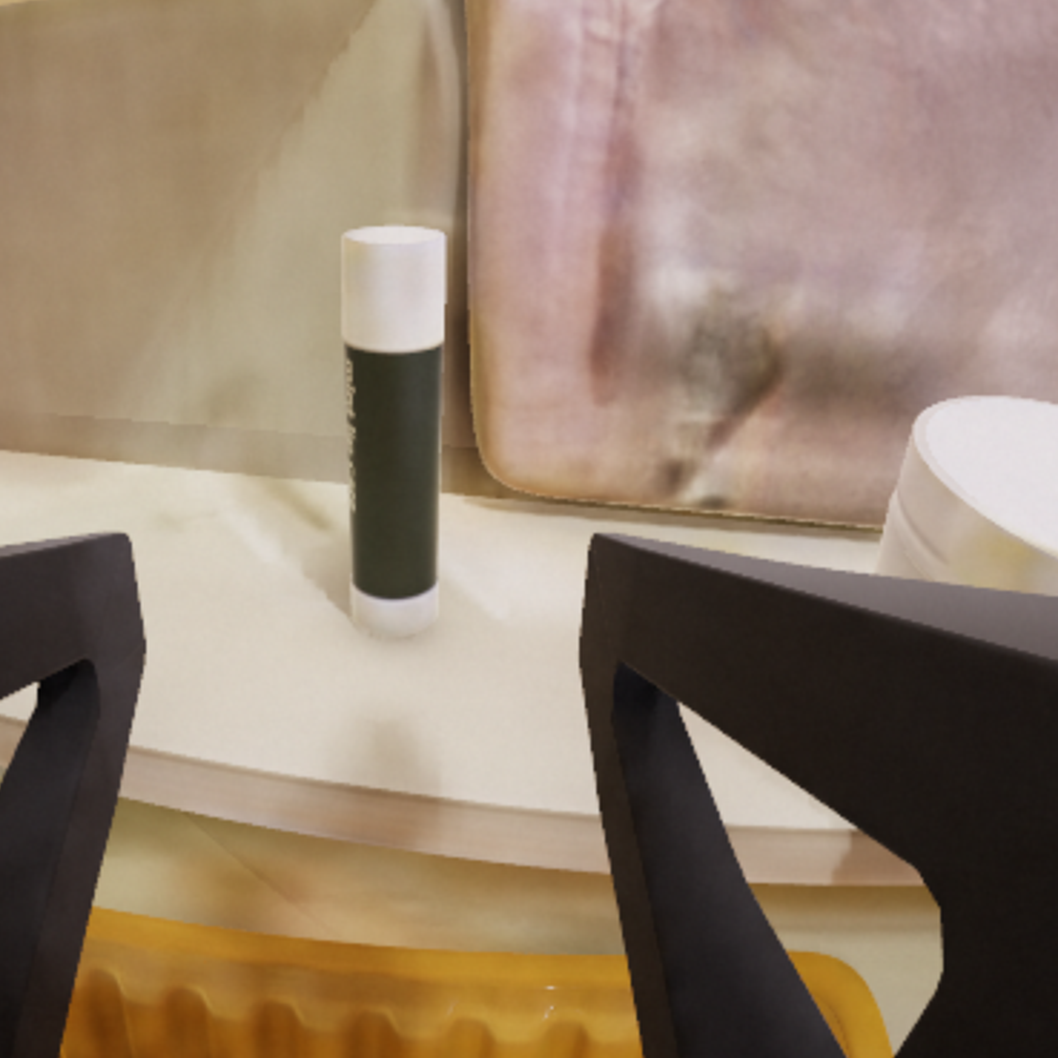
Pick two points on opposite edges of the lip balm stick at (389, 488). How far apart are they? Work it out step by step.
True size ≈ 1.5 cm
Edge pixels: (346, 488), (441, 488)
Size in the image = 441 - 346 = 95 px
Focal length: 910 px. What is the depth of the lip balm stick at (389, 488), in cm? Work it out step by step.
Depth = focal length * true size / size in the image = 910 * 1.5 / 95 = 14.4 cm
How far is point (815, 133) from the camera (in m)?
0.144
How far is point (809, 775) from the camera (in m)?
0.039
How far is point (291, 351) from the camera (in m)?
0.201
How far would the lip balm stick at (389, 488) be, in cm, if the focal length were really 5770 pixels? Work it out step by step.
Depth = focal length * true size / size in the image = 5770 * 1.5 / 95 = 91.1 cm
